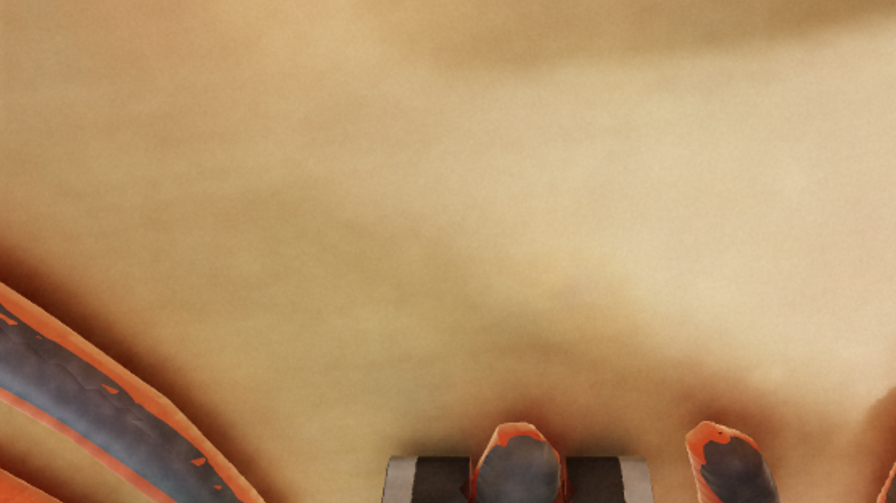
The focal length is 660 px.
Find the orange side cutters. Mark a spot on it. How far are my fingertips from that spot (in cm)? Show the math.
Where the fingertips would meet: pixel (517, 467), depth ≈ 12.5 cm
Orange side cutters: pixel (37, 375), depth ≈ 9.0 cm
Forward = object depth - fingertip depth = 9.0 - 12.5 = -3.5 cm
Right of the fingertips ≈ -6.6 cm
Down from the fingertips ≈ -2.4 cm
Straight-line distance = √(forward² + right² + down²) = √((-3.5)² + (-6.6)² + (-2.4)²) = 7.8 cm
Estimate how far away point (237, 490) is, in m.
0.116
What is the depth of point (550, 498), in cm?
10.5
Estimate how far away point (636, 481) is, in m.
0.113
